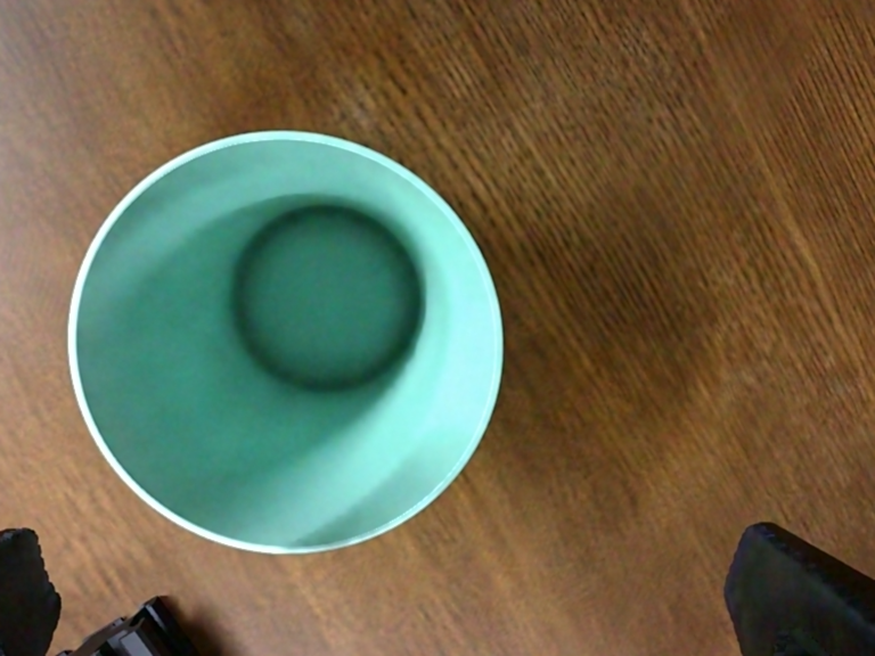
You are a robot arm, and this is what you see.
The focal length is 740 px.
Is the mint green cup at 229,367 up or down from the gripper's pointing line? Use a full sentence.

In gripper coordinates, the vertical direction toward the mint green cup at 229,367 is down.

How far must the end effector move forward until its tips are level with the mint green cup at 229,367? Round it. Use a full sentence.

The axial distance from the jaws to the mint green cup is 9 cm.

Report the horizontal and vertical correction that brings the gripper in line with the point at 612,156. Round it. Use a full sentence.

To line the gripper up with the point at 612,156, it should move 6 cm right and 2 cm up.

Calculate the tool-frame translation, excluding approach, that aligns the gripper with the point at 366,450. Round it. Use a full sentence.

The sideways and vertical offset from the gripper's axis to the point at 366,450 is 1 cm left and 3 cm down.

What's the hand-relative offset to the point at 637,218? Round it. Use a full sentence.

Getting the fingertips onto the point at 637,218 requires moving 7 cm right, 1 cm up and 13 cm forward.

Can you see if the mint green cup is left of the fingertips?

Yes.

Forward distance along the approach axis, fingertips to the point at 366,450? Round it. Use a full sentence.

In the gripper's forward direction, the gap from the tips to the point at 366,450 measures 7 cm.

